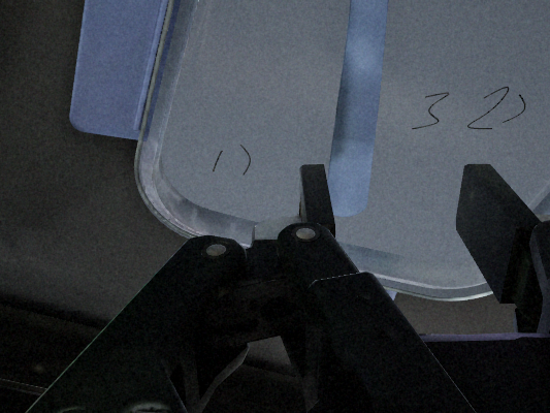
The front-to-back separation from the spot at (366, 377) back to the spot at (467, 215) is 3.2 inches.
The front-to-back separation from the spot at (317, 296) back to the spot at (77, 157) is 5.2 inches.
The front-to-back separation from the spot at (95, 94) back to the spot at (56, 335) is 3.3 inches.
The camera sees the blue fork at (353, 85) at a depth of 7.5 inches.
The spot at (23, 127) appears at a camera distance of 8.6 inches.
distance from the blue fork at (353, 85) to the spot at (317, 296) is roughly 4.4 inches
